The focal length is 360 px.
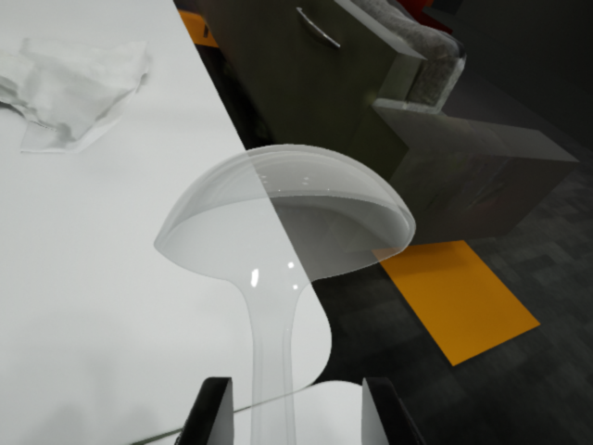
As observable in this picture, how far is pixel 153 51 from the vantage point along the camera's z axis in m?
0.530

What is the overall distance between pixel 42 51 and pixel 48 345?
378 mm

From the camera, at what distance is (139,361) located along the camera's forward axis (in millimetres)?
216

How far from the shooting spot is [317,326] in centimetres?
27.7

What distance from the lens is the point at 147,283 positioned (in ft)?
0.838

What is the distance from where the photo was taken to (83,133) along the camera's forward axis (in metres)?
0.346

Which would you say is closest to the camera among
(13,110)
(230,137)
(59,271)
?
(59,271)

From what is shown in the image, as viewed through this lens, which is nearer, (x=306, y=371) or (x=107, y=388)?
(x=107, y=388)

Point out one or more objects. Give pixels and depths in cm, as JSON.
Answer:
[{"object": "clear spoon", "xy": [352, 224], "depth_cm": 10.4}, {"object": "crumpled whitish sheet", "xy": [94, 94], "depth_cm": 40.0}]

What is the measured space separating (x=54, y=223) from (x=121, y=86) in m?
0.230

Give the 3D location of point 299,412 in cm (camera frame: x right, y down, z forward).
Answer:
(0.2, 11.9, 22.4)

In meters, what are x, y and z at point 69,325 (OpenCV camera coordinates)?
(-0.138, 0.063, 0.218)

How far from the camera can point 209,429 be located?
75mm

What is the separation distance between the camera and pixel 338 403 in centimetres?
23.5

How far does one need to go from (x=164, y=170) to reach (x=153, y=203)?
5.0 centimetres

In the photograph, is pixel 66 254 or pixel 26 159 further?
pixel 26 159

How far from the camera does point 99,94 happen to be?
403 millimetres

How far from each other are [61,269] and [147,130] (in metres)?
0.195
